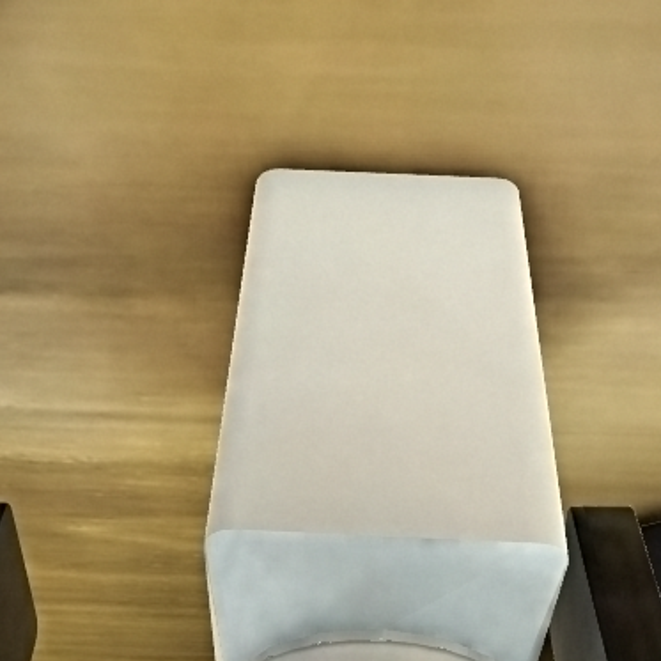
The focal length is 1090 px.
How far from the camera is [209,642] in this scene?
23.0 cm

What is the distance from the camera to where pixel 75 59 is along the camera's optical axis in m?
0.128

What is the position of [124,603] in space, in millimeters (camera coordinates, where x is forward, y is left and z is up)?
(220, 40, -53)

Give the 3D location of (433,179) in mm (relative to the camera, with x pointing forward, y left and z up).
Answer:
(136, -13, 19)

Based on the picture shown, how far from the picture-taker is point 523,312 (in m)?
0.120

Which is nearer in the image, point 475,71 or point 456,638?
point 456,638

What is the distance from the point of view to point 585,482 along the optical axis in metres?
0.185

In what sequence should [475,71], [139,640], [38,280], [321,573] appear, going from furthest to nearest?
[139,640] → [38,280] → [475,71] → [321,573]

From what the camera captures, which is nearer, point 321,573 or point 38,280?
point 321,573

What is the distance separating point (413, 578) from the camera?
0.102 m

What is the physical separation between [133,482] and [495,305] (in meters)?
0.091

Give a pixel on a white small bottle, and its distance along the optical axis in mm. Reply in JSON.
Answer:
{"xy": [463, 544], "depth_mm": 101}

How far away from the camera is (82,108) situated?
0.133m

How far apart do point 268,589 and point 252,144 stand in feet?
0.190

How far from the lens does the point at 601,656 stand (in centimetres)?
10.3

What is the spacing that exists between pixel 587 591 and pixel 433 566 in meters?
0.018

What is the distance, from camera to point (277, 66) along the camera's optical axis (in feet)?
0.418

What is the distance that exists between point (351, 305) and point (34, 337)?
64mm
